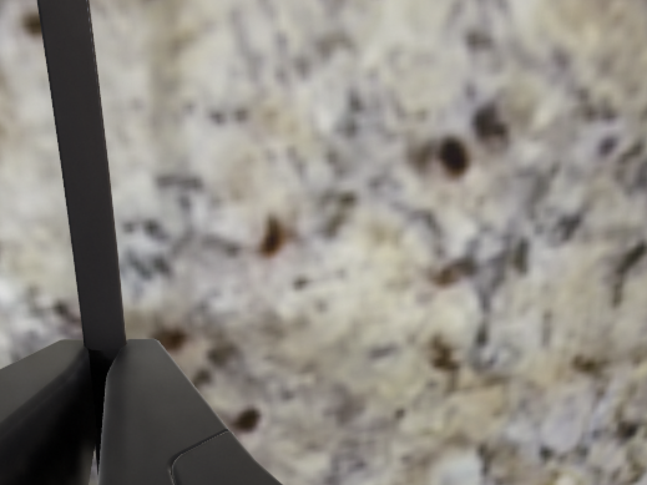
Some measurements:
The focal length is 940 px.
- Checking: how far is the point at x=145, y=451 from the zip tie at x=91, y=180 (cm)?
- Around 3.5 cm.
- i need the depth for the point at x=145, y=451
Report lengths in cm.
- Around 7.1 cm.
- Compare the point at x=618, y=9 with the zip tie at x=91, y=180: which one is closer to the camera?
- The zip tie at x=91, y=180.
